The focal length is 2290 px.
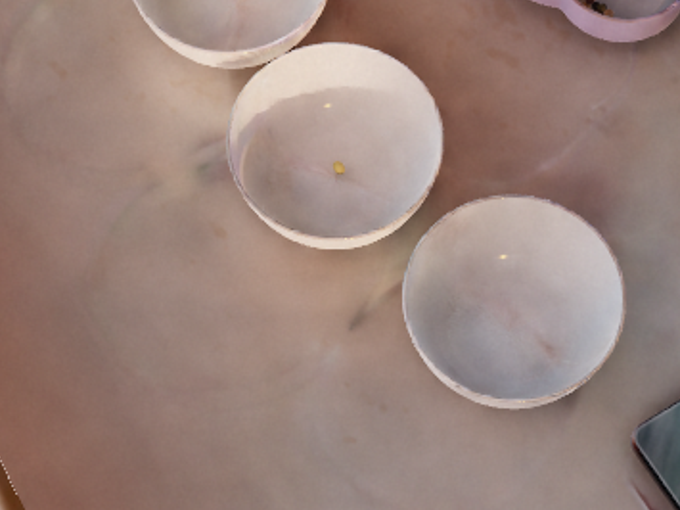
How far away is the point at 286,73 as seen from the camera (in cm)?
127.7

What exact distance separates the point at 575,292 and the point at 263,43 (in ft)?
0.77

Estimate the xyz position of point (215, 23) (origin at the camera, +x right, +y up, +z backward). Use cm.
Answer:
(-7.2, 13.4, -133.3)

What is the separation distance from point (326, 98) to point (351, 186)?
53 millimetres

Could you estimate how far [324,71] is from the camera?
1.29 m

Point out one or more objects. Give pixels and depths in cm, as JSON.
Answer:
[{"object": "small white bowl", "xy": [305, 106], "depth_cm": 129.9}]

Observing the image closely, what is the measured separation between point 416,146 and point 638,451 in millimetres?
212

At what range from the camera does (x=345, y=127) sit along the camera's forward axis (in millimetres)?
1304

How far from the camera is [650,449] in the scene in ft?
4.00

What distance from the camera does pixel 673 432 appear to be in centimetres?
122.5

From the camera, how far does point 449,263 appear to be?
1255 millimetres

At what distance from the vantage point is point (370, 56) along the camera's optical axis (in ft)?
4.17

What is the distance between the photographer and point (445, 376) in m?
1.19

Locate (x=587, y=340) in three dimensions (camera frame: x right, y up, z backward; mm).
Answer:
(135, -46, -1244)
